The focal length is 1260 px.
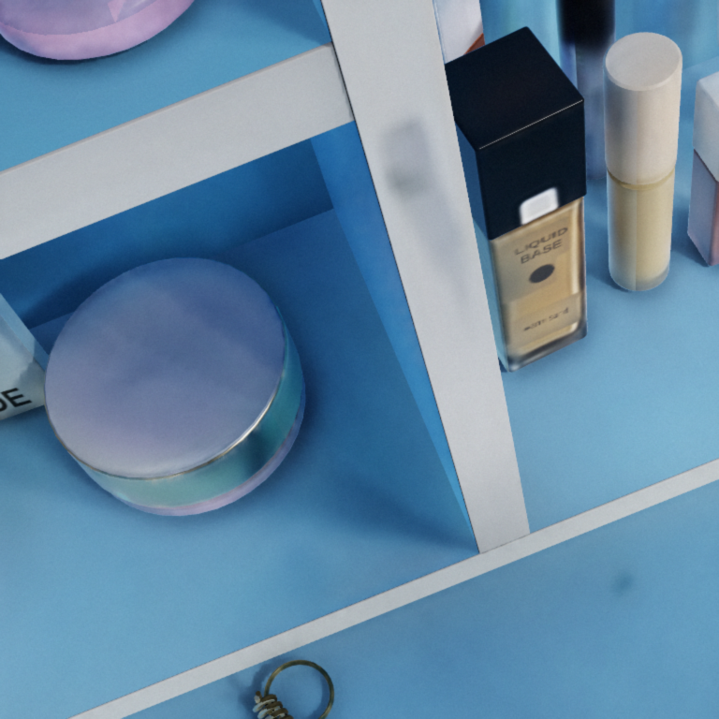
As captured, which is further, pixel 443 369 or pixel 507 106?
pixel 507 106

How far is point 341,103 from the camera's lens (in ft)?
0.611

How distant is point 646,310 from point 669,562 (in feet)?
0.245

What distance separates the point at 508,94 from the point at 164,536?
0.544 feet

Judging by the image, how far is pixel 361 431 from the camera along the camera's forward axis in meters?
0.372

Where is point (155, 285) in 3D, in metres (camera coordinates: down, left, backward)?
(-0.022, 0.060, -0.371)

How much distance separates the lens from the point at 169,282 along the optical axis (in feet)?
1.217

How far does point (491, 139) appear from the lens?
0.279 m

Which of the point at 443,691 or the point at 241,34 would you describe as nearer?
the point at 241,34

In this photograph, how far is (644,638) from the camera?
13.50 inches

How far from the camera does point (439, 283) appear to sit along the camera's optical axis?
23.1 centimetres

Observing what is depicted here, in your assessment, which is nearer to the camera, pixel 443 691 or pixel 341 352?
pixel 443 691

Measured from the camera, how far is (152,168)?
7.26 inches

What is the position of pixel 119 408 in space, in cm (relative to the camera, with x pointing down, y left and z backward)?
(1.4, 6.7, -35.3)

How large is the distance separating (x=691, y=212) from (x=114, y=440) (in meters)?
0.180

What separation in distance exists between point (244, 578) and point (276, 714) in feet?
0.126

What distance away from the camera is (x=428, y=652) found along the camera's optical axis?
35.2cm
